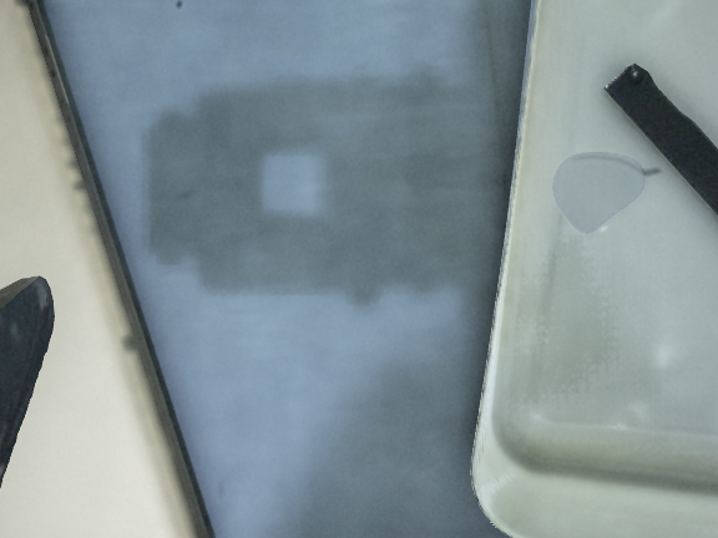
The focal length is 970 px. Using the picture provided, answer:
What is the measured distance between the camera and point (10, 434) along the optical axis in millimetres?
112

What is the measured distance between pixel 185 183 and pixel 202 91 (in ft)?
0.06

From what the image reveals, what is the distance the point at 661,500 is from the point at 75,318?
11.9 cm

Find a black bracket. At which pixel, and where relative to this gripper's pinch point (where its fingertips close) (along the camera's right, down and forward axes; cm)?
(699,173), offset (5.9, -1.4, 5.1)

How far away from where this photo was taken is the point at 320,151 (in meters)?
0.20

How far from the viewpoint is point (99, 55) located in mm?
197

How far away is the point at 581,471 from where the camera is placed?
19.4 centimetres

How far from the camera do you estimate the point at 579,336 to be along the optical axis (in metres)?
0.20

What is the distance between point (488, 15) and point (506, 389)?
76mm

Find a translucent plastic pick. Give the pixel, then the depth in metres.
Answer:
(592,184), 0.192 metres

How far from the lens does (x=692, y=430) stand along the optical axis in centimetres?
19.5

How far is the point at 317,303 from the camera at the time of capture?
199 millimetres

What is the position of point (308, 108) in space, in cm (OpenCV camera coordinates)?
(-1.0, -3.3, 19.8)

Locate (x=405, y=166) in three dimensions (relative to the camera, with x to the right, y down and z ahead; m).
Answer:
(0.010, -0.021, 0.198)

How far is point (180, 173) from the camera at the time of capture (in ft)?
0.65

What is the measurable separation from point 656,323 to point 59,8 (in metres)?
0.14
